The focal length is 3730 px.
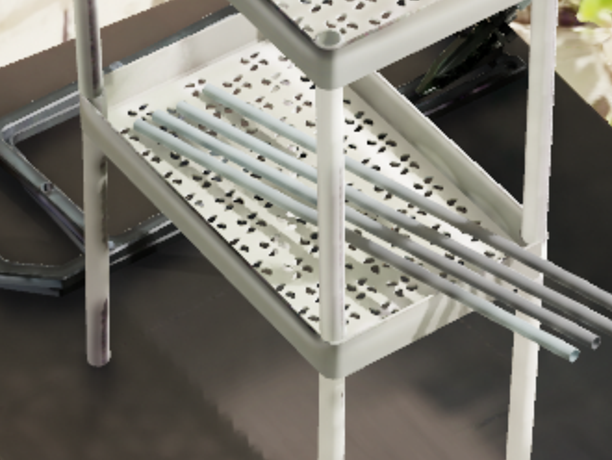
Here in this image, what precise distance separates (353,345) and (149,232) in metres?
0.453

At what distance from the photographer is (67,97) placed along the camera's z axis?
9.535 ft

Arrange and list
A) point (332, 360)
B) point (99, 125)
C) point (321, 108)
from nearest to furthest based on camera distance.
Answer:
1. point (321, 108)
2. point (332, 360)
3. point (99, 125)

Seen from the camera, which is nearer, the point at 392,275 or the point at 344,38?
the point at 344,38

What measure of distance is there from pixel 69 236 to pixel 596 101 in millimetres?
1117

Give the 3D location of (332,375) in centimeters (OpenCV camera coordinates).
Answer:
(1.7, 9.3, 238.5)

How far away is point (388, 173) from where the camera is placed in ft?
8.283

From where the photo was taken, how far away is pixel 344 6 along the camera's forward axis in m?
2.258

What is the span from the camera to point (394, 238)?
2.431 metres

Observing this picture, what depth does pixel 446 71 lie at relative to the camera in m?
2.876

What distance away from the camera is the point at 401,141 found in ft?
8.357

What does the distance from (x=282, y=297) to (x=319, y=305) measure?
5.1cm

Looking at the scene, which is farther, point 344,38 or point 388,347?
point 388,347

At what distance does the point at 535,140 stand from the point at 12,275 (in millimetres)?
549

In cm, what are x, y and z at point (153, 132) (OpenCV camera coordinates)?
(-10.4, -6.6, 253.9)

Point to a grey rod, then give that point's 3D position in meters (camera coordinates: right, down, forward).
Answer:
[542, 316], at (0.150, 0.055, 2.359)

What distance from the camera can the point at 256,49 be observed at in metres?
2.617

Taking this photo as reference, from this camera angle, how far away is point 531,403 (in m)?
2.543
